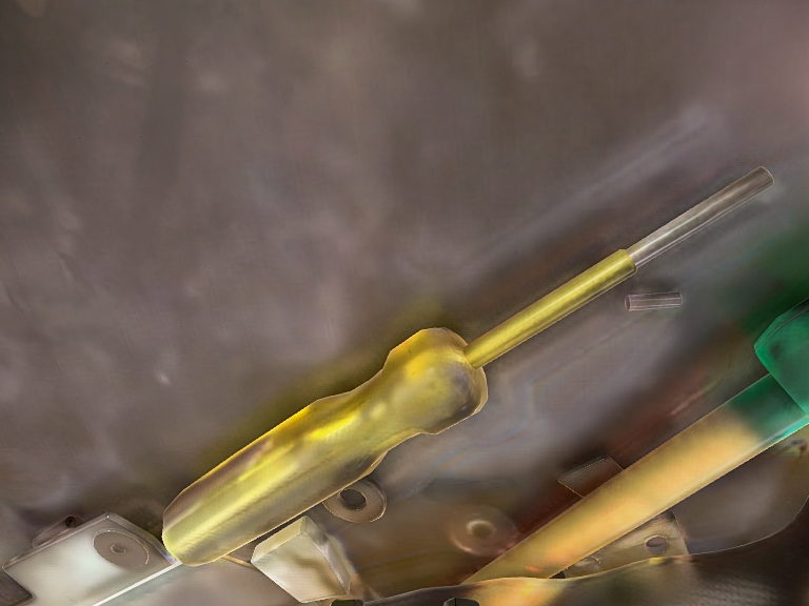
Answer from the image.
range to the green screwdriver at 787,363 from gripper tips: 3 in
closer object to fingertips the short steel pin at 672,302 vs the small off-white block: the small off-white block
L/R of the point at 124,370 w.r.t. gripper: left
pre-approach gripper alignment for the point at 411,257: 0 in right, 2 in up
the point at 124,370 vertical alignment error from the gripper axis, hand camera: 1 in up
